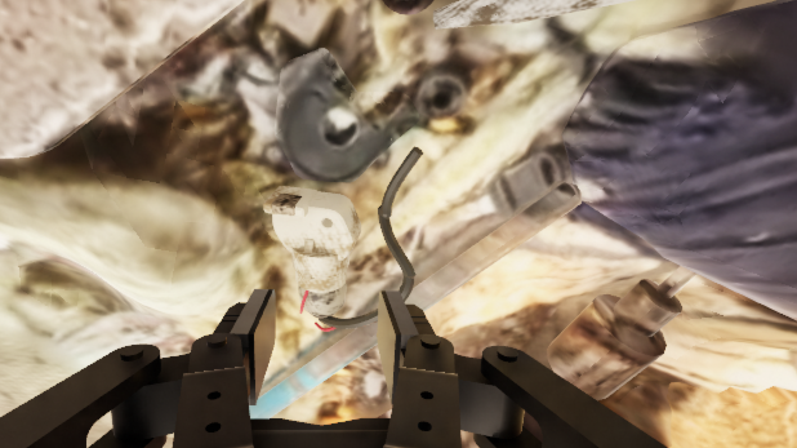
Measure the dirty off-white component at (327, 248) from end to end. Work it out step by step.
True span ≈ 5.8 cm
Edge pixels: (299, 187), (344, 285)
Apparent span = √((344 - 299)² + (285 - 187)²) = 108 px
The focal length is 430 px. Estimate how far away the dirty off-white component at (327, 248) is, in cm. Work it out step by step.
Distance from the camera = focal length × true span / apparent span = 430 × 5.8 / 108 = 23.1 cm
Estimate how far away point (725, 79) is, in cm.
16.3
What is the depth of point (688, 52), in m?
0.171
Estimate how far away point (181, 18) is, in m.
0.138
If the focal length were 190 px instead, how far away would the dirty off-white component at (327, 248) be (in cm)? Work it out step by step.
Distance from the camera = focal length × true span / apparent span = 190 × 5.8 / 108 = 10.2 cm
